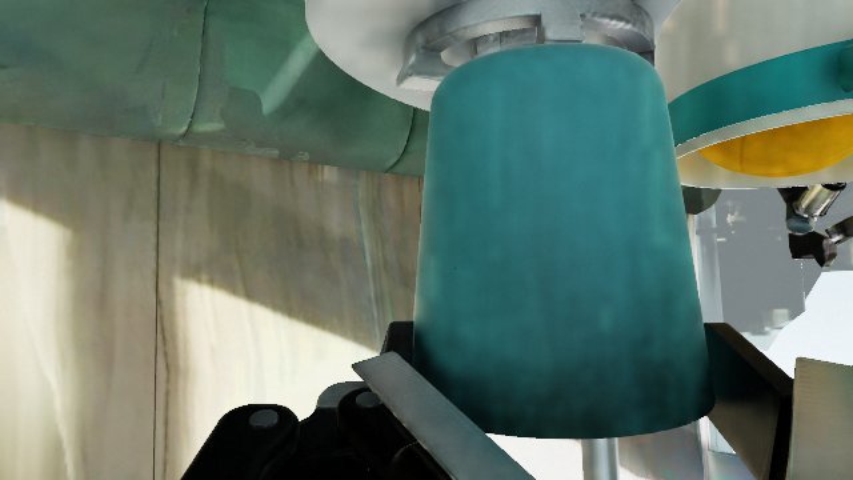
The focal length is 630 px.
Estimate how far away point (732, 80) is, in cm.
19.3
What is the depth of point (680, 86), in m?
0.216
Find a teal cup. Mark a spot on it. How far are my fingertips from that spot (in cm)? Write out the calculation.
Where the fingertips would meet: pixel (550, 340), depth ≈ 17.0 cm
Teal cup: pixel (547, 164), depth ≈ 13.2 cm
Forward = object depth - fingertip depth = 13.2 - 17.0 = -3.8 cm
Right of the fingertips ≈ -0.8 cm
Down from the fingertips ≈ -4.3 cm
Straight-line distance = sqrt(forward^2 + right^2 + down^2) = sqrt((-3.8)^2 + (-0.8)^2 + (-4.3)^2) = 5.8 cm
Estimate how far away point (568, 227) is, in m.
0.130
